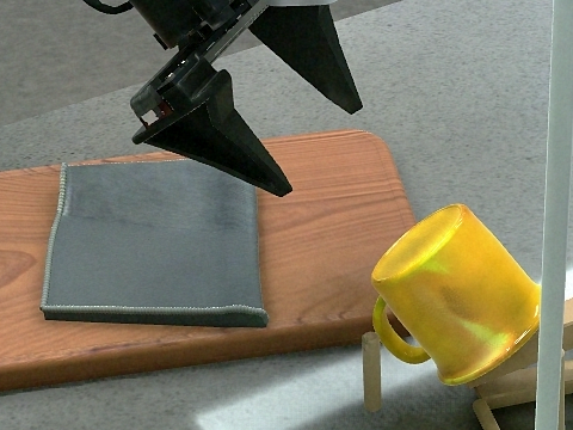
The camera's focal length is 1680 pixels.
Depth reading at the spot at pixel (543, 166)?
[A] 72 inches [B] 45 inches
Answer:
B
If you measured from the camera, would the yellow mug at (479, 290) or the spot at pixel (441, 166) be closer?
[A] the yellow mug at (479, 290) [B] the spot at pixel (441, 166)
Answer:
A
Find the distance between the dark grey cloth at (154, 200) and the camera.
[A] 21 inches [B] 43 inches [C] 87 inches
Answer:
B
